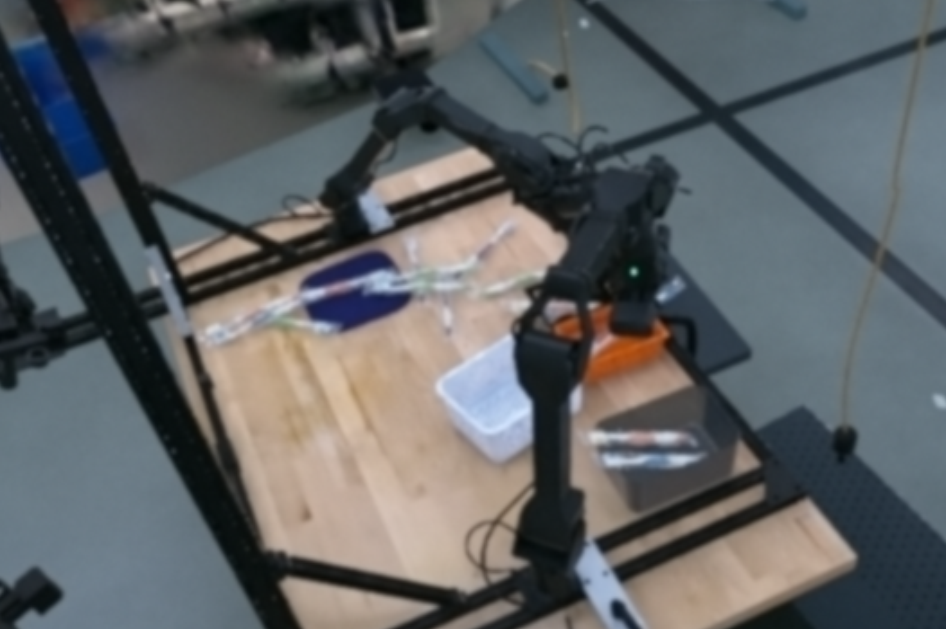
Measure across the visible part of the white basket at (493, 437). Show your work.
Physical size: about 16.5 cm
Opposite edges: (469, 359), (524, 447)
Size in pixels = sqrt((524 - 469)^2 + (447 - 359)^2) = 104 px
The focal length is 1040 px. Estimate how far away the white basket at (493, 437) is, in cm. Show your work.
Depth = focal length * physical size / size in pixels = 1040 * 16.5 / 104 = 165.0 cm
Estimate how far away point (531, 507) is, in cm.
132.5
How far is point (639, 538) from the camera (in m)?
1.479
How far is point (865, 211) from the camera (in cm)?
308.7
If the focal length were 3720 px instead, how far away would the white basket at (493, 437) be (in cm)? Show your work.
Depth = focal length * physical size / size in pixels = 3720 * 16.5 / 104 = 590.2 cm
